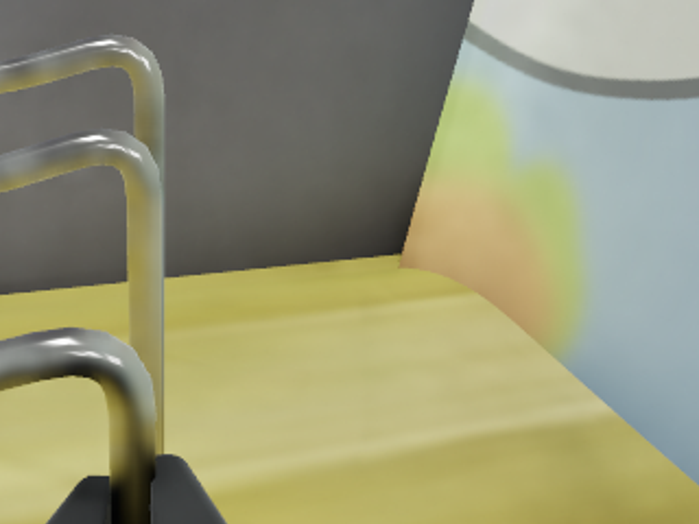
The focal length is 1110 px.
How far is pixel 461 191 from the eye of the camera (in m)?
0.404

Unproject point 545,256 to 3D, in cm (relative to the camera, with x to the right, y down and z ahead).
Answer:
(6.4, -0.1, 38.6)

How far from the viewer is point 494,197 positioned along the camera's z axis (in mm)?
400

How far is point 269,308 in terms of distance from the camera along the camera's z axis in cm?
37.3

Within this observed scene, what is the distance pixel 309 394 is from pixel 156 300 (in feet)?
0.649

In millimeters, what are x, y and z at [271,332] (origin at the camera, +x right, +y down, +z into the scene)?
(-25, 23, 361)

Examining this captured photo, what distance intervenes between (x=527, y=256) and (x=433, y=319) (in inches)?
1.50

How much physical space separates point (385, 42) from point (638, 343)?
0.399 ft

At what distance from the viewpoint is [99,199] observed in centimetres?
34.8

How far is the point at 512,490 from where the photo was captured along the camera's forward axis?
12.43 inches

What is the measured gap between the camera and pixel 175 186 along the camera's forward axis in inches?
14.10

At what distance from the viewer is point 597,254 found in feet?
1.205

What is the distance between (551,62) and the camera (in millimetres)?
378

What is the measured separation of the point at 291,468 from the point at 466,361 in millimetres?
89

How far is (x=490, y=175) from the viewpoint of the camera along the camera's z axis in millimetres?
399

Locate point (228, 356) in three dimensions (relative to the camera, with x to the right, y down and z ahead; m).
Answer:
(-0.038, 0.030, 0.343)

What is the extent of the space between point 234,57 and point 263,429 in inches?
4.48
